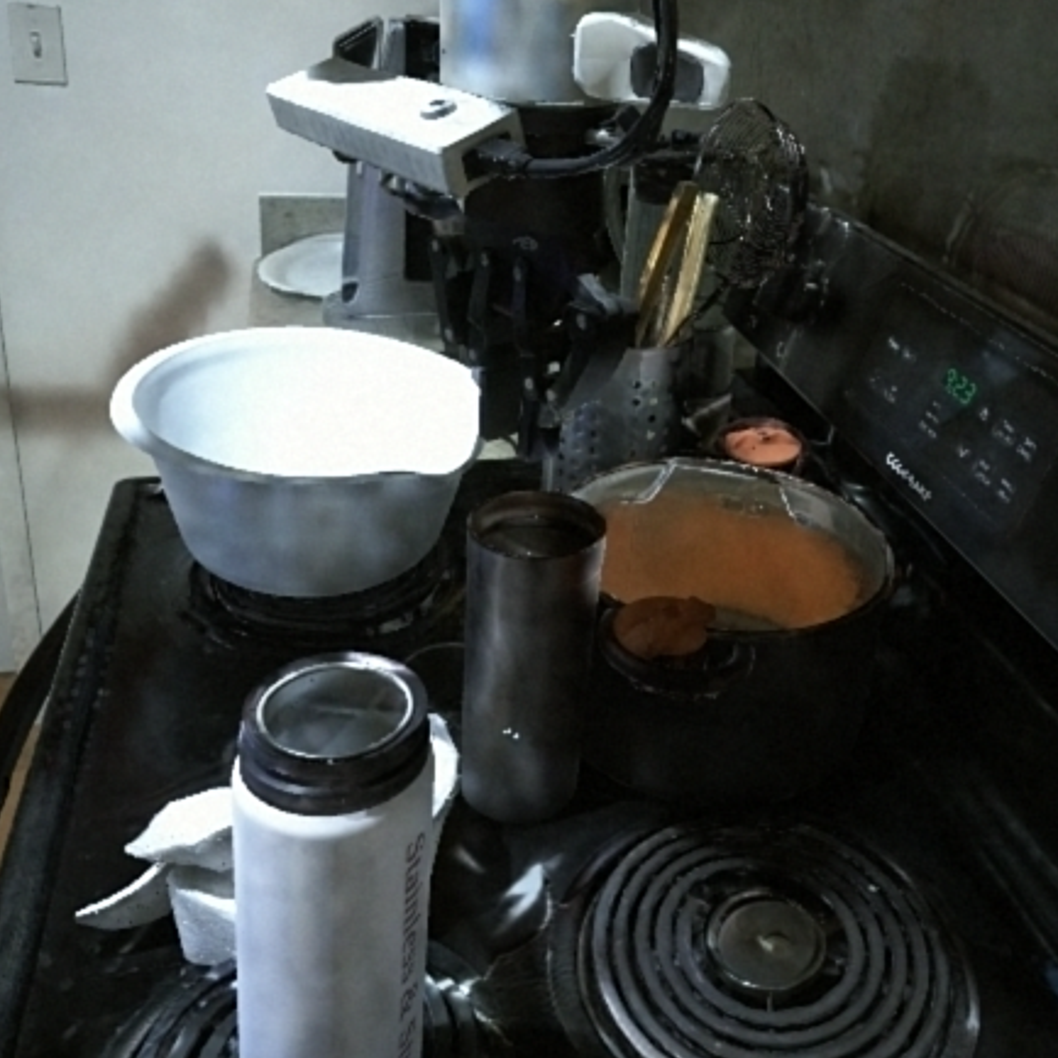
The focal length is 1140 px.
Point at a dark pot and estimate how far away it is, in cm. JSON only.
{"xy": [744, 695], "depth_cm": 67.1}
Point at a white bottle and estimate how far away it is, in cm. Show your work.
Pixel: (372, 783)
Opposite edges: (234, 864), (429, 864)
Size in pixels = 429 − 234 = 195 px
True size ≈ 6.9 cm
Distance = focal length × true size / size in pixels = 1140 × 6.9 / 195 = 40.3 cm
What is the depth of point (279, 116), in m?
0.491
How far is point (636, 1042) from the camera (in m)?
0.545
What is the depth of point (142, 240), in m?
1.760
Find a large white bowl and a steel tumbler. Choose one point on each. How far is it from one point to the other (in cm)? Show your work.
Large white bowl: at (355, 467), depth ≈ 100.9 cm
Steel tumbler: at (538, 719), depth ≈ 65.0 cm
Difference in the image plane ≈ 23.7 cm
Depth difference = 100.9 − 65.0 = 35.9 cm
Total distance = √(difference in the image plane² + depth difference²) = √(23.7² + 35.9²) = 43.0 cm
